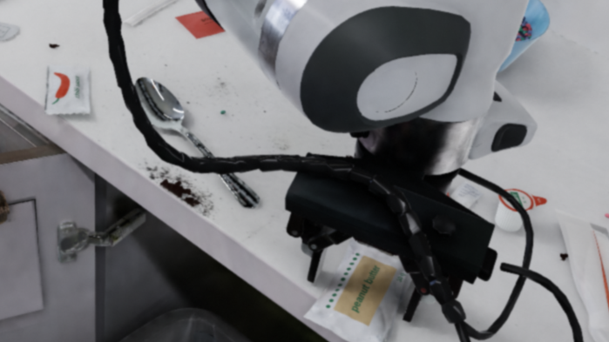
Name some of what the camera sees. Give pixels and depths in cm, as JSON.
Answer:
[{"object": "long wrapper", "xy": [592, 259], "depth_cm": 81.2}, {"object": "metal spoon", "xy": [165, 117], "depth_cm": 89.0}, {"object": "white packet", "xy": [346, 311], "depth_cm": 72.5}]

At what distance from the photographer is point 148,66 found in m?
0.956

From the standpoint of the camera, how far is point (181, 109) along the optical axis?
2.921 ft

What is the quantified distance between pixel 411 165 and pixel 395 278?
189mm

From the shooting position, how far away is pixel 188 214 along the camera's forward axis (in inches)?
31.60

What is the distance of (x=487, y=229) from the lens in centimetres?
57.1

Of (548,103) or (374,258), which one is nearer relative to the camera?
(374,258)

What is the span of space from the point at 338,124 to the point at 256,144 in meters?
0.378

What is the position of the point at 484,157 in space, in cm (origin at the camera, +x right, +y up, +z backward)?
(18.7, 1.4, -92.4)

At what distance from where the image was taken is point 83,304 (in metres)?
1.048

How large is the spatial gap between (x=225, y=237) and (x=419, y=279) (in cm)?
18.3

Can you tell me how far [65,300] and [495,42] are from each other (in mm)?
666

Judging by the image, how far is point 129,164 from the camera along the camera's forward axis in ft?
2.724

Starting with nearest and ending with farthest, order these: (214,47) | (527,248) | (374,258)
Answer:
(527,248)
(374,258)
(214,47)

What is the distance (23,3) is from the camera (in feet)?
3.326

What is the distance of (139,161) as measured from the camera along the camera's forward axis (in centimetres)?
83.6

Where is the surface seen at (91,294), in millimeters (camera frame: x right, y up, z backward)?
(-250, -145, -1043)

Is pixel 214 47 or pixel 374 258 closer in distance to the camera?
pixel 374 258
